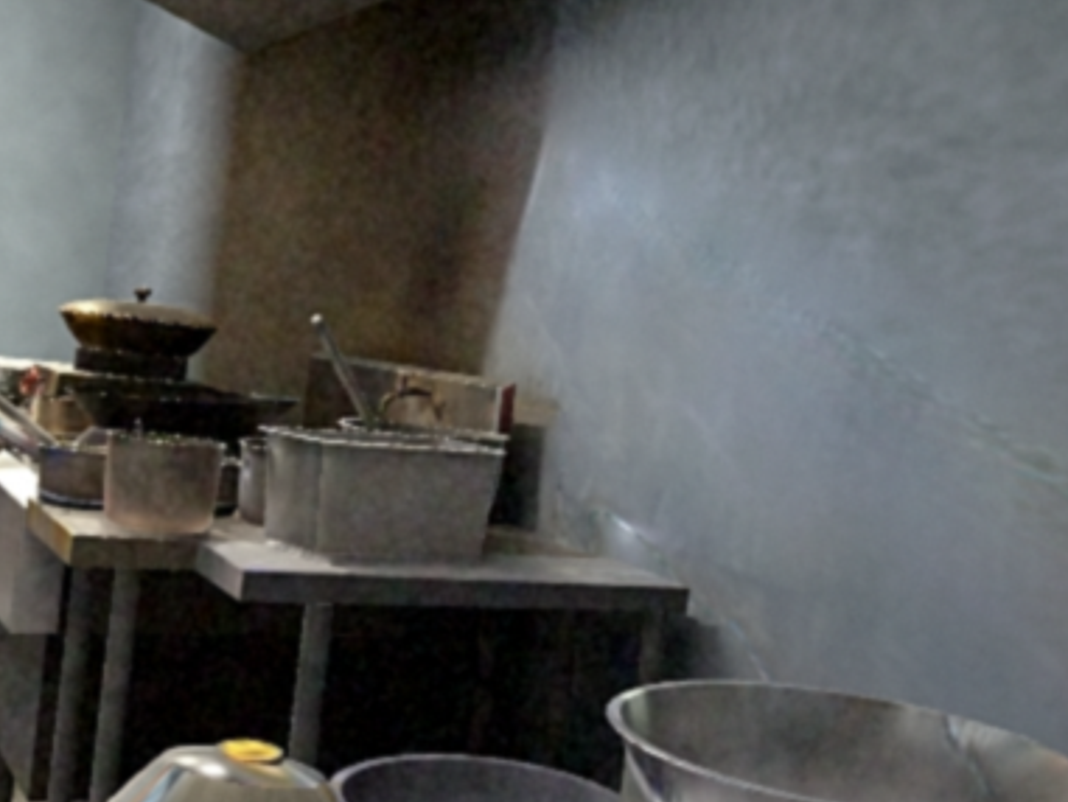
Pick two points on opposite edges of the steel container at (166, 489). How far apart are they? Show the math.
True span ≈ 14.9 cm
Edges: (104, 478), (217, 488)
Apparent span = √((217 - 104)² + (488 - 478)²) = 113 px
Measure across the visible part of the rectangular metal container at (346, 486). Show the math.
True span ≈ 31.0 cm
Edges: (266, 488), (490, 502)
Apparent span = √((490 - 266)² + (502 - 488)²) = 224 px
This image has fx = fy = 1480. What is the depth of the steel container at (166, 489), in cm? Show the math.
Distance from the camera = focal length · true span / apparent span = 1480 · 14.9 / 113 = 195.2 cm
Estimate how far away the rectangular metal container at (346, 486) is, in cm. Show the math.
Distance from the camera = focal length · true span / apparent span = 1480 · 31.0 / 224 = 204.8 cm
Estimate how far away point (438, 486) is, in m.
2.016
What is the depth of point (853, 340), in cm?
188.0
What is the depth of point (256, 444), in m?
2.215
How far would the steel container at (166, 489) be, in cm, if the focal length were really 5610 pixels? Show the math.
Distance from the camera = focal length · true span / apparent span = 5610 · 14.9 / 113 = 739.7 cm
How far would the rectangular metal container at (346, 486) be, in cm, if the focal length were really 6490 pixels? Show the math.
Distance from the camera = focal length · true span / apparent span = 6490 · 31.0 / 224 = 898.2 cm
